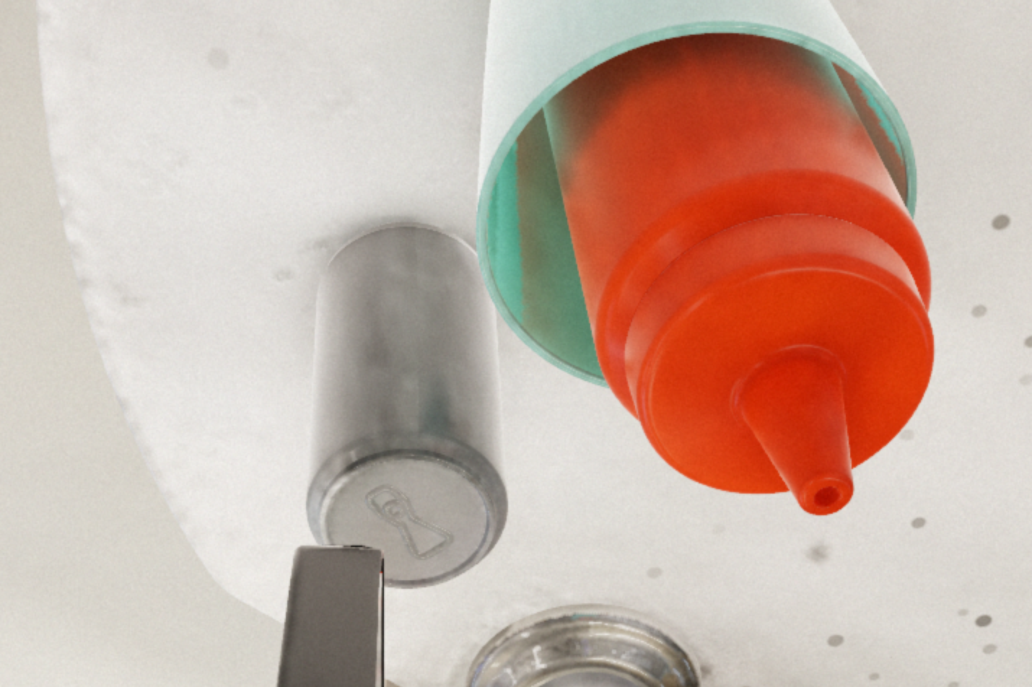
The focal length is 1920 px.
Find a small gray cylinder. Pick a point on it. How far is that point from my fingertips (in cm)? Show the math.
Where the fingertips would meet: pixel (763, 594), depth ≈ 16.9 cm
Small gray cylinder: pixel (425, 375), depth ≈ 25.9 cm
Forward = object depth − fingertip depth = 25.9 − 16.9 = 9.0 cm
Right of the fingertips ≈ -2.8 cm
Down from the fingertips ≈ -3.1 cm
Distance = √(forward² + right² + down²) = √(9.0² + (-2.8)² + (-3.1)²) = 9.9 cm
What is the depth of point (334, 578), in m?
0.15
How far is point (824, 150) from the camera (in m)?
0.19
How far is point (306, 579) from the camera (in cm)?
15.1
